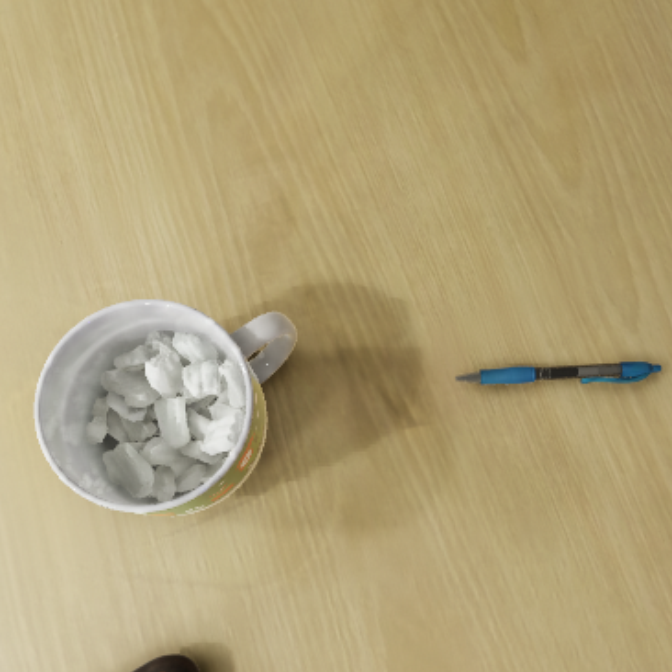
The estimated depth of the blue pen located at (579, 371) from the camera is 45.3 centimeters.
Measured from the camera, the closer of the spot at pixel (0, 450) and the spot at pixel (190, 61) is the spot at pixel (0, 450).
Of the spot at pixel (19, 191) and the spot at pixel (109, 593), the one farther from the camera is the spot at pixel (19, 191).
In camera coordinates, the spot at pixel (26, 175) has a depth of 53.4 centimeters.
